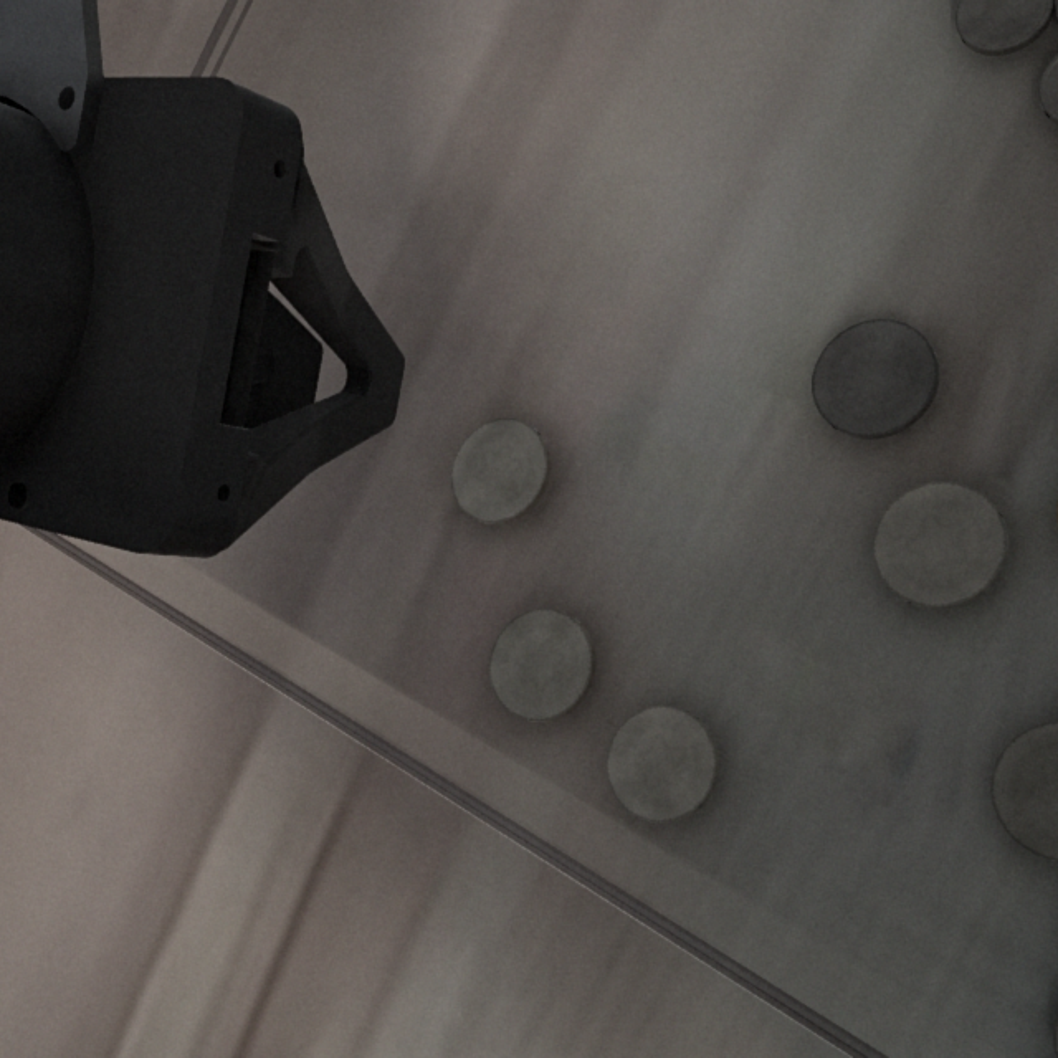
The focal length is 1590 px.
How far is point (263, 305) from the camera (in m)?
0.248
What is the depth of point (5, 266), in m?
0.212
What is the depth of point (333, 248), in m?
0.276
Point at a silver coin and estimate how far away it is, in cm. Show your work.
Location: (503, 475)
Opposite edges: (500, 418), (500, 524)
Size in pixels = 524 - 418 = 106 px
True size ≈ 2.5 cm
Depth = focal length × true size / size in pixels = 1590 × 2.5 / 106 = 37.5 cm
